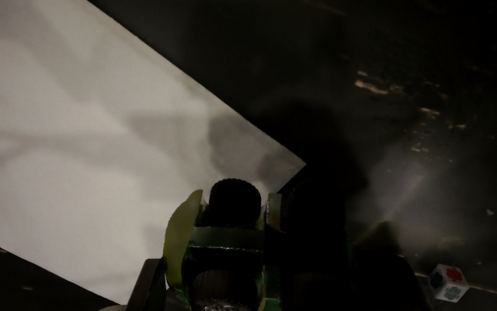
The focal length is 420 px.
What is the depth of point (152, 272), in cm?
16.0
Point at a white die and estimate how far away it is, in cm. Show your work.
Pixel: (450, 278)
Endpoints: (434, 297), (459, 269)
Size in pixels = √((459 − 434)² + (297 − 269)²) = 38 px
True size ≈ 2.5 cm
Depth = focal length × true size ÷ size in pixels = 420 × 2.5 ÷ 38 = 27.6 cm
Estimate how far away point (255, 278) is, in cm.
17.9
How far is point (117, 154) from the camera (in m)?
0.219
